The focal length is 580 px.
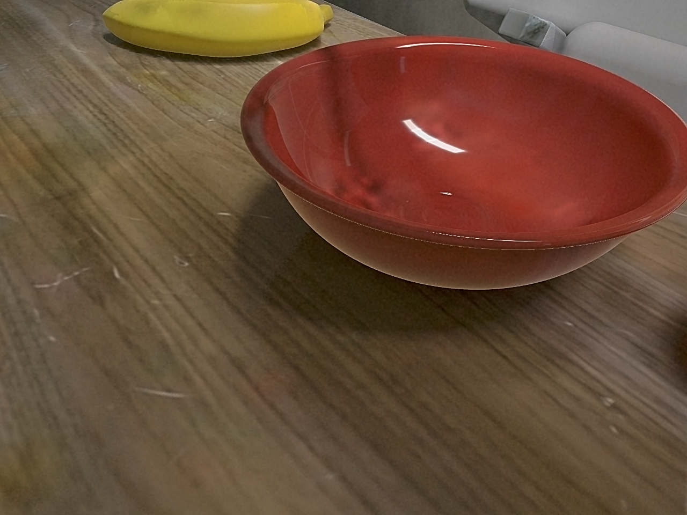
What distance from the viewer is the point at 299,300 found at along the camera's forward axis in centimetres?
21.4

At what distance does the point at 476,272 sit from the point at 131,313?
121 mm

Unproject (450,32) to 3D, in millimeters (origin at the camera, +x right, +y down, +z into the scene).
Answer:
(266, -558, 1441)

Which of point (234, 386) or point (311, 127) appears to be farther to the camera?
point (311, 127)

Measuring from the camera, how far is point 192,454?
164 millimetres

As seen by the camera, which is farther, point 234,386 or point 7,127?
point 7,127

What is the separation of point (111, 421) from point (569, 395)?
141 mm

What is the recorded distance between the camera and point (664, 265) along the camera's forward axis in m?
0.236

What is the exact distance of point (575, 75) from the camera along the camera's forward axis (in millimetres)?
256

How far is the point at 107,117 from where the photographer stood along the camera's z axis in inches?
12.81

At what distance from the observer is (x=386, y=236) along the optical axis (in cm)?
17.0

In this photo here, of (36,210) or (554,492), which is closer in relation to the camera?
(554,492)

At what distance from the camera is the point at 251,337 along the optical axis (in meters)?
0.199

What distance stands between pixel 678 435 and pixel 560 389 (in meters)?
0.035

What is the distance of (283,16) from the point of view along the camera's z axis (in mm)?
384

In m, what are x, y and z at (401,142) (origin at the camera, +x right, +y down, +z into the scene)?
(0.028, -0.056, 0.280)

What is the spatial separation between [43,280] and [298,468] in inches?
4.98
